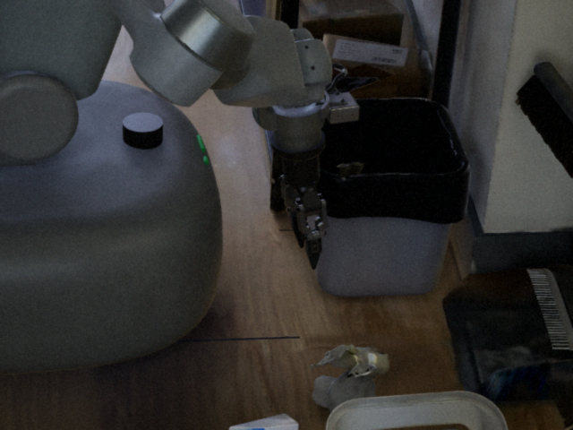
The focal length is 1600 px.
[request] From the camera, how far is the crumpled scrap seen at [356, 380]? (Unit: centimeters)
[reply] 225 cm from the camera.
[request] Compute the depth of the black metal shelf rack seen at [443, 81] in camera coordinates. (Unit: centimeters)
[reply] I'd say 263 cm.
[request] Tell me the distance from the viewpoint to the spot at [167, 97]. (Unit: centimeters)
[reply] Roughly 170 cm.
